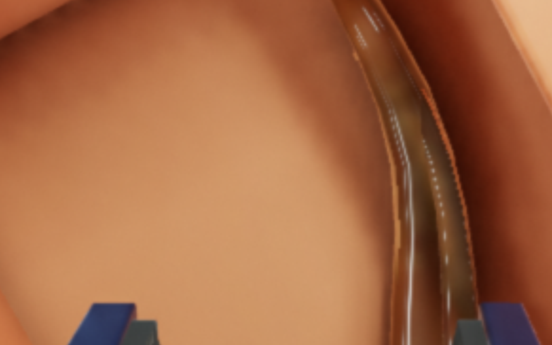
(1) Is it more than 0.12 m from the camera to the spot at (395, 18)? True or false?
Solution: true
